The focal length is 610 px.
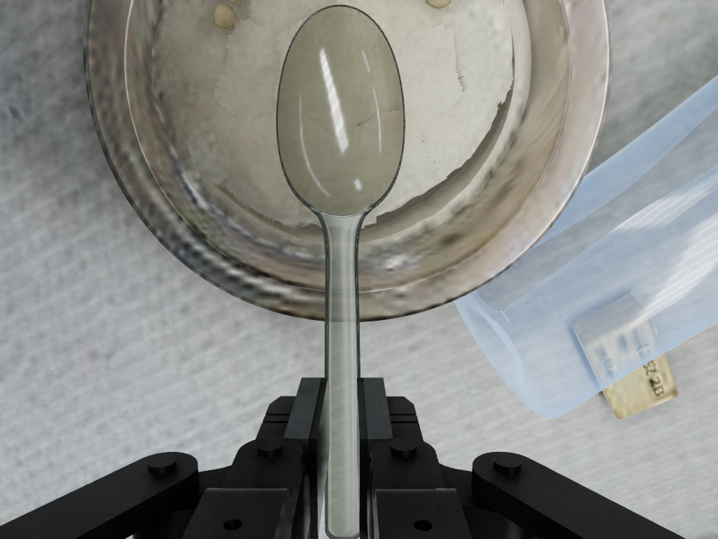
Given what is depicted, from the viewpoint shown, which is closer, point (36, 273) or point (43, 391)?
point (36, 273)

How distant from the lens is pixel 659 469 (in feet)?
0.88

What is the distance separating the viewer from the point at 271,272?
0.599ft

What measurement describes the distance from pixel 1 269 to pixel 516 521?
20.5 cm

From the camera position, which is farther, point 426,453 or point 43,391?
point 43,391

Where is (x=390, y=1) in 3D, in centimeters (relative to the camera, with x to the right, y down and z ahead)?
(0.9, -7.2, 16.3)

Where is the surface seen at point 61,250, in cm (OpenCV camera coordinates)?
(-10.8, -0.7, 22.0)

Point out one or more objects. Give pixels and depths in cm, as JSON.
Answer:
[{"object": "smoky clear spoon", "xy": [344, 154], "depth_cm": 14.4}]

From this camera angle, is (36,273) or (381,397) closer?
(381,397)

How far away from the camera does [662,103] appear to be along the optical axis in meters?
0.20

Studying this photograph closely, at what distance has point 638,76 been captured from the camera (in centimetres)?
19.2

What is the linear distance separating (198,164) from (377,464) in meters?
0.11

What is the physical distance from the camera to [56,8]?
0.18 meters

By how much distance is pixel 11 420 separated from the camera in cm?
25.5

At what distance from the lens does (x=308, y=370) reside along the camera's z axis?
0.24 meters

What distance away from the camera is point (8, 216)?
214 mm

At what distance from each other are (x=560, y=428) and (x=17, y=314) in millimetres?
223

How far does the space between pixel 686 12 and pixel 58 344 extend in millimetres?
249
